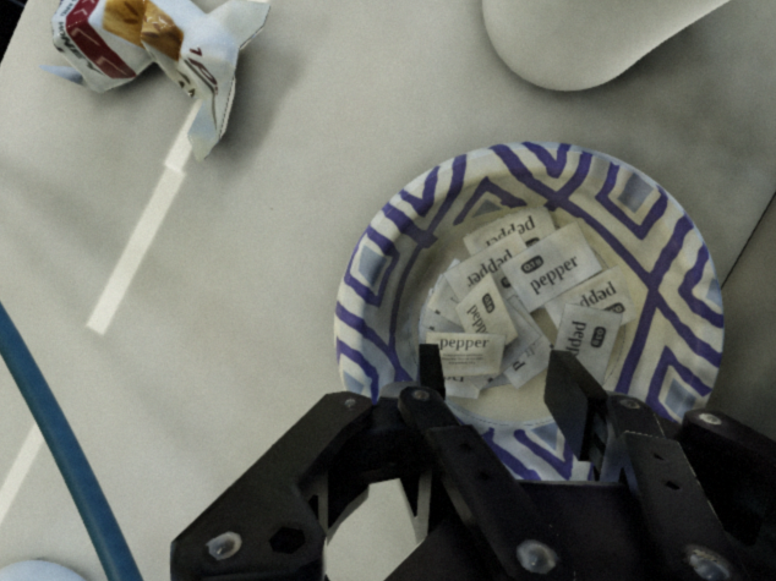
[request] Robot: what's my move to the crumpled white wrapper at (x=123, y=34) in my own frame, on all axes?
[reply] left by 0.148 m, then up by 0.127 m, then forward by 0.050 m
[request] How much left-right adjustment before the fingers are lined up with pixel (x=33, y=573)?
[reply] left by 0.223 m
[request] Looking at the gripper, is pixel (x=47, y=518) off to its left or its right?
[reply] left
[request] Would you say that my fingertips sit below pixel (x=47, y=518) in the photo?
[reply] no
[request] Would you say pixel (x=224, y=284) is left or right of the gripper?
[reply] left
